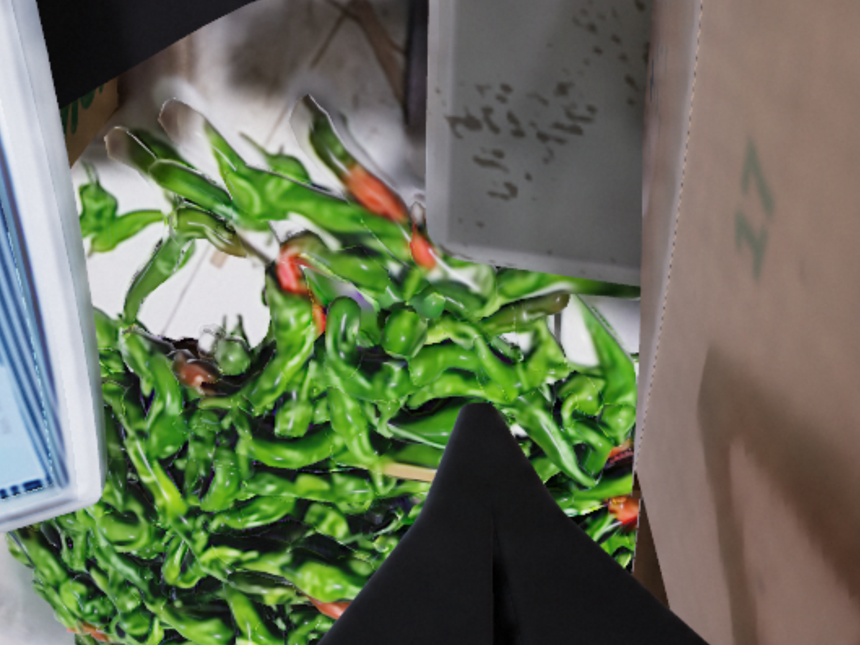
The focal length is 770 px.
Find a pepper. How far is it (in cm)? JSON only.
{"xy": [335, 166], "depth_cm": 47.9}
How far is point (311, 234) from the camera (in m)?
0.51
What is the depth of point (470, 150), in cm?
36.2
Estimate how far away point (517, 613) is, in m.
0.06
